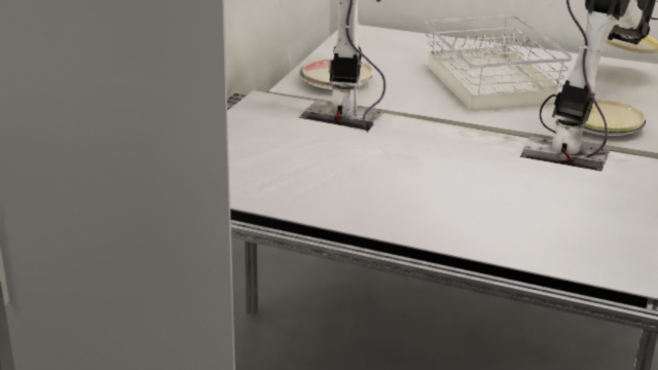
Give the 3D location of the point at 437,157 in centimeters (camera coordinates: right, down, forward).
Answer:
(27.5, -6.9, 245.5)

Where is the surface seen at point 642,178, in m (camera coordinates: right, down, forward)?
(0.768, -0.016, 2.375)

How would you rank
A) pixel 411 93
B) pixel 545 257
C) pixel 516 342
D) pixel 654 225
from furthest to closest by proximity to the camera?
pixel 516 342, pixel 411 93, pixel 654 225, pixel 545 257

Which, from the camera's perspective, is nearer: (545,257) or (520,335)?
(545,257)

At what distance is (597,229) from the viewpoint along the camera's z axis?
84.37 inches

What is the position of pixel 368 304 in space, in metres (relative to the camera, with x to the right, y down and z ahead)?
(0.131, 0.398, 3.213)

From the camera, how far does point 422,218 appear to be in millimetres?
2172

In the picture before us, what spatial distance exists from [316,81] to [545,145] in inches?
27.84

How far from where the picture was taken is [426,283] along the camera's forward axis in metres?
3.337

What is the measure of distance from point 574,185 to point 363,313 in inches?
41.26

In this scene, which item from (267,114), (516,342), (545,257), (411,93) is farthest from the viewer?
(516,342)

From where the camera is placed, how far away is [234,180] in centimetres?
231.9

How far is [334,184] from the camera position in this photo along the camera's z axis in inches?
90.98

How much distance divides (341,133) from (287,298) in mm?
855

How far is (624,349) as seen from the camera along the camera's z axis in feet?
9.911

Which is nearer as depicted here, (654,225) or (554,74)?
(654,225)

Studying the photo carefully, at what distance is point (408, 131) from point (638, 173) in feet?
1.971

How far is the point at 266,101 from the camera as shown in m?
2.764

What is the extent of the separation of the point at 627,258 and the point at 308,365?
1186mm

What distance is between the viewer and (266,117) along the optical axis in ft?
8.724

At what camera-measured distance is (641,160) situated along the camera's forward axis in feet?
8.083

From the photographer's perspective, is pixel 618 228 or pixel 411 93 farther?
pixel 411 93

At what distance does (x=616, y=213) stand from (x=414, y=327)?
1.046 meters
